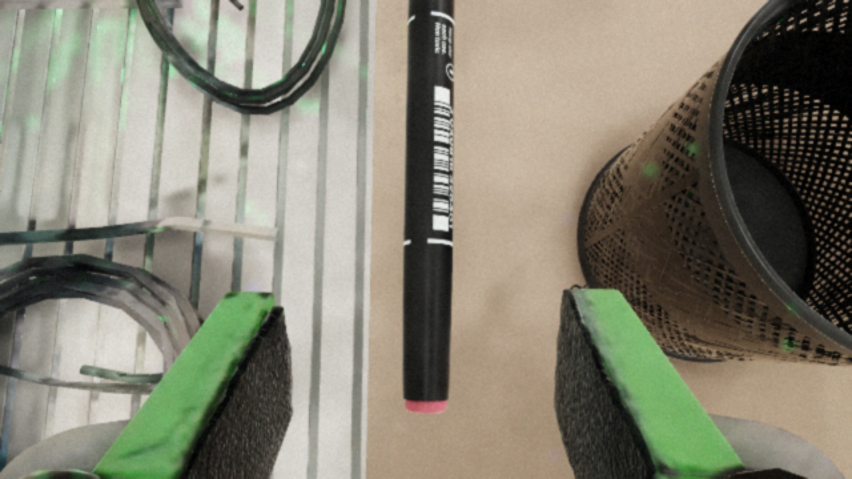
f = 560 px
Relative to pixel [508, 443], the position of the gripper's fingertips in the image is higher.
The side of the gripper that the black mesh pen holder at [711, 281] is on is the right.
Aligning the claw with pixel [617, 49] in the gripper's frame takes 7.3 cm right and 3.8 cm up.
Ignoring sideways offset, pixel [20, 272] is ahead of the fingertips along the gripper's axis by 21.6 cm.
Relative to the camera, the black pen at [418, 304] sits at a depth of 11.4 cm.
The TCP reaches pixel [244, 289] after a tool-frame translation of 11.0 cm left, 10.3 cm down and 23.1 cm forward.
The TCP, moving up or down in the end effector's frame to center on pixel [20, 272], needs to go 8.5 cm down.
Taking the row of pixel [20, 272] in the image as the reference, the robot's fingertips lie below it.
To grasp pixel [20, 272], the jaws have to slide left.
